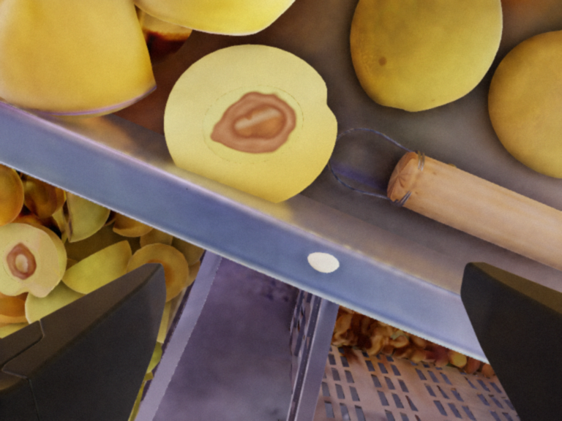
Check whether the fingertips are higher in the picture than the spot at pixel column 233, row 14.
no
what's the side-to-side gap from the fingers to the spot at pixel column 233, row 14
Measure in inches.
left by 0.9
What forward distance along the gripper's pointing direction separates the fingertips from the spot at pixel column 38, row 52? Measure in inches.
1.5
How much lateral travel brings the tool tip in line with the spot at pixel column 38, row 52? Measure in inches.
left by 3.1
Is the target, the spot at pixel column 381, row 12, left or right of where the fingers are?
right
